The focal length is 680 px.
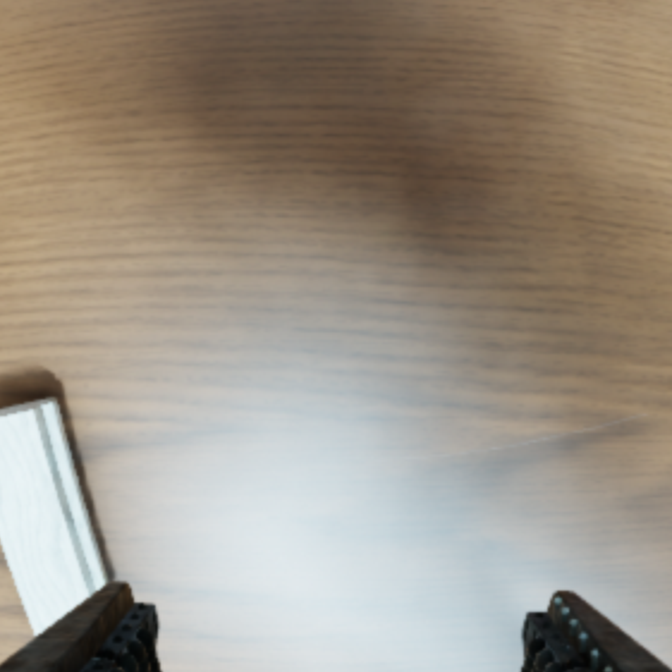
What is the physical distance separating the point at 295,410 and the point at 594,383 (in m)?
0.11

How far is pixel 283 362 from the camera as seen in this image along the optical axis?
0.760 feet

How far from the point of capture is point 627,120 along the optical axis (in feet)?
0.72

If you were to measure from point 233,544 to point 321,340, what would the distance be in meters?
0.08

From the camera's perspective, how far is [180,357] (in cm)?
23.2

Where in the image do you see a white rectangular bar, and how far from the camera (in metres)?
[46, 572], 0.222 metres

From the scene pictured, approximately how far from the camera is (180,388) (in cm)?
23.3

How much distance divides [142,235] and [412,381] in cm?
10.6

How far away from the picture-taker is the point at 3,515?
21.9cm

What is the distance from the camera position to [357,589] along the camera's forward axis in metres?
0.24

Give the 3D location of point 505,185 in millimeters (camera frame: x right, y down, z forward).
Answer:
(56, -53, 222)

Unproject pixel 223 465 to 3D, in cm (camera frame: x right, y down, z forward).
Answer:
(-4.0, 4.5, 23.6)

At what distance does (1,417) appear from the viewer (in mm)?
215

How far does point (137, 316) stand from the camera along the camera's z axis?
230mm
